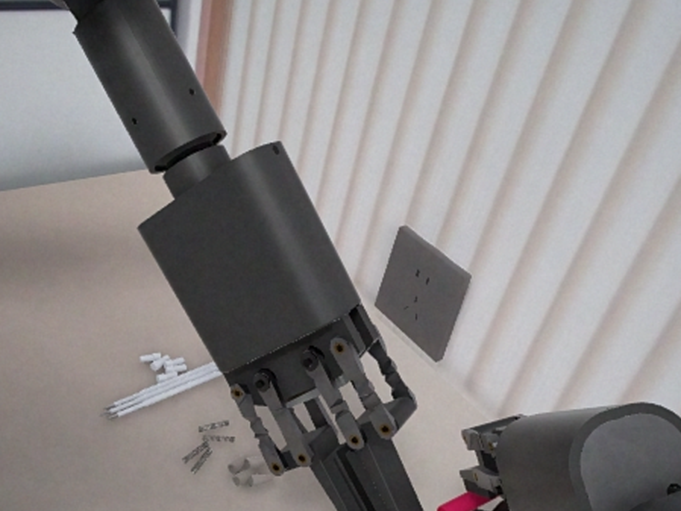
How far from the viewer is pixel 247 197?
1.175 feet

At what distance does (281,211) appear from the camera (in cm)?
35.9

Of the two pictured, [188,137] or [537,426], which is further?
[188,137]

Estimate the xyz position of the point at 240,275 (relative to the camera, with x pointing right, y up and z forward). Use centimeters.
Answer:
(-5.1, -1.0, 37.2)

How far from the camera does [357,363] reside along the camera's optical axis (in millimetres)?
359

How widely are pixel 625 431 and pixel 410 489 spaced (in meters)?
0.178

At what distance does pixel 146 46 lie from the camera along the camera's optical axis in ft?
1.221

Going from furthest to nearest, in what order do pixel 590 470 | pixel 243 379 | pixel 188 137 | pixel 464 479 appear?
pixel 464 479 > pixel 243 379 > pixel 188 137 > pixel 590 470

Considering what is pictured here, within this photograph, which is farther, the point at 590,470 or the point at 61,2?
the point at 61,2

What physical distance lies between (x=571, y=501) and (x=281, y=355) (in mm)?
184

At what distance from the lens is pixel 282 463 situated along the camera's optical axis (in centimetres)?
39.8

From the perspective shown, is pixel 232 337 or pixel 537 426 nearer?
pixel 537 426

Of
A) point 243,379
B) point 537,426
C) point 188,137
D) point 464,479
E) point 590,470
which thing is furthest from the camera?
point 464,479

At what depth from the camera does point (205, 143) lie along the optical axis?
38.5 centimetres

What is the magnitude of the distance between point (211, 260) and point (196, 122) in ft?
0.231

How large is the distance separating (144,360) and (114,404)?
2.02 inches

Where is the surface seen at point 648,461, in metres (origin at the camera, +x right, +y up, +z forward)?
(0.099, -0.067, 0.235)

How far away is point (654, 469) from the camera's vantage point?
9.25 inches

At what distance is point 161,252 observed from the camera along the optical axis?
1.284ft

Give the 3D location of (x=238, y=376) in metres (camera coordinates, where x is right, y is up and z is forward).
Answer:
(-0.057, -0.068, 0.402)

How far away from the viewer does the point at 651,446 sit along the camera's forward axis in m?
0.236

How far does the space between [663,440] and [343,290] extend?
171 mm
